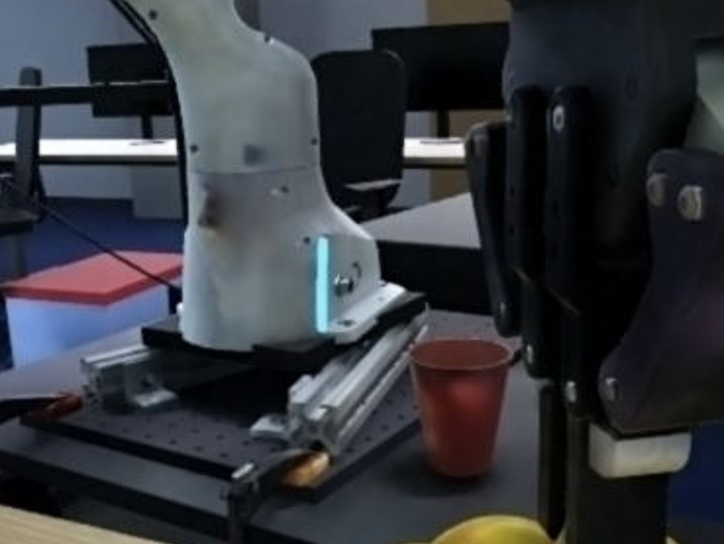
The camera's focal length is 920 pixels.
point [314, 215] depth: 0.751 metres
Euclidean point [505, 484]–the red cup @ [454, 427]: 0.054 metres
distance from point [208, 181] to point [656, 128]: 0.593 metres
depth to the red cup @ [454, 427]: 0.639 metres
